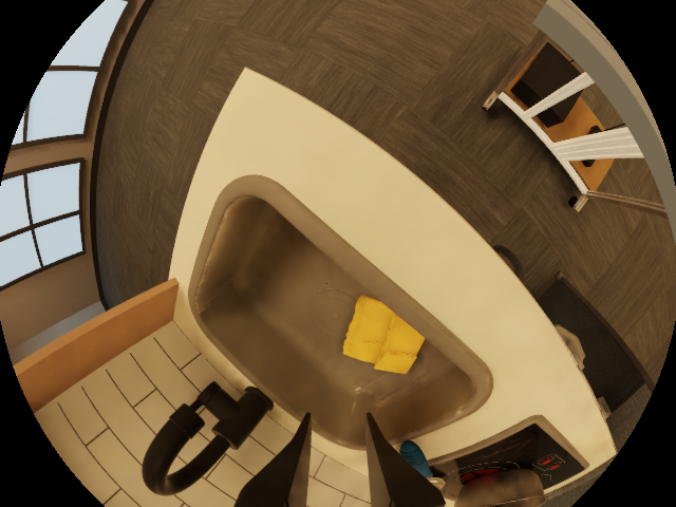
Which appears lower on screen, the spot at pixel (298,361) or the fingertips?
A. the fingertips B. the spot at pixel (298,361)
A
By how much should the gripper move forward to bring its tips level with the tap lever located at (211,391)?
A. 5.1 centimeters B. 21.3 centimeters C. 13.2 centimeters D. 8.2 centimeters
A
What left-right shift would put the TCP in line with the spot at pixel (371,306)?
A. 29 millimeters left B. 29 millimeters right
B
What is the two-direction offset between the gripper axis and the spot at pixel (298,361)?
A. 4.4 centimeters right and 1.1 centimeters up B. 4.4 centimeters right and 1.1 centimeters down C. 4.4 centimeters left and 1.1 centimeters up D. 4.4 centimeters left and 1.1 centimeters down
D
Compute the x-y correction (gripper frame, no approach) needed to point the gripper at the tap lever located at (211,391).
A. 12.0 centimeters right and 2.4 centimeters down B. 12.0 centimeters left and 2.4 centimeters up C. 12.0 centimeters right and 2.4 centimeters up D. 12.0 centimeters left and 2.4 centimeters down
D
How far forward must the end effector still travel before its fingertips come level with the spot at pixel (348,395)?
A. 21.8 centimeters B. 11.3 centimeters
B
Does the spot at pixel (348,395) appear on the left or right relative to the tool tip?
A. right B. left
A
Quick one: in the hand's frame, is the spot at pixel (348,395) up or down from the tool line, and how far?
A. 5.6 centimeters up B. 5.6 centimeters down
B
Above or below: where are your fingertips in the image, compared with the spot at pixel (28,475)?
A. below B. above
B
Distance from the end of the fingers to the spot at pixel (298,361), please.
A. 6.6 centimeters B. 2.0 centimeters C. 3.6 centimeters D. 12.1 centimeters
D
